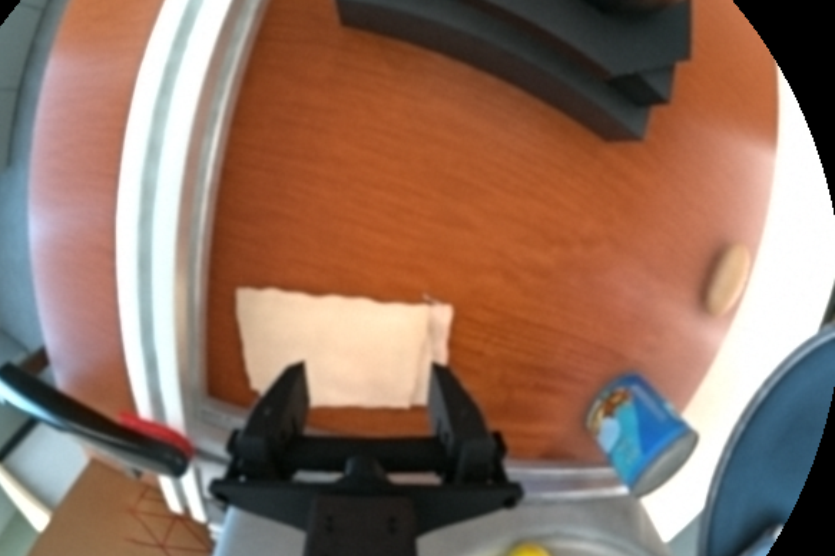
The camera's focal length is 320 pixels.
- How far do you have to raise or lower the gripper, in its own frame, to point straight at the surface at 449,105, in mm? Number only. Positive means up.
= 127
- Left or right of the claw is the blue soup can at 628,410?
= right
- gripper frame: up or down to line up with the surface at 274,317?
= up
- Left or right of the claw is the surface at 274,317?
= left
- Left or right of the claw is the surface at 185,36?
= left
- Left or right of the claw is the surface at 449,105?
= right
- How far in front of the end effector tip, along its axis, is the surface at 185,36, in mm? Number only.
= 12
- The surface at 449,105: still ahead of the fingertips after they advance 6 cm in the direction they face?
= No
